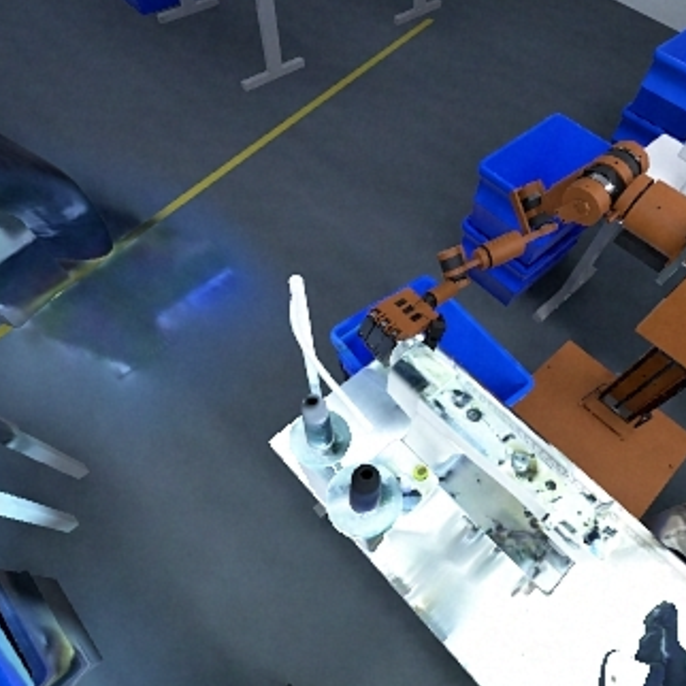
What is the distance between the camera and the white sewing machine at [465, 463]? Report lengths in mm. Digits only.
1020
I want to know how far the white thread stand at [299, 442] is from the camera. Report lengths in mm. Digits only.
759
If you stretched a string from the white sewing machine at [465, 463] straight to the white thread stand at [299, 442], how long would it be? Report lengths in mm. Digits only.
481
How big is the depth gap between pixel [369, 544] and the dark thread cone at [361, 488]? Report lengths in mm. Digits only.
303
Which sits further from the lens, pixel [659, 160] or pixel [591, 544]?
pixel [659, 160]
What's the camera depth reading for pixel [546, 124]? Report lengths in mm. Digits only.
1962
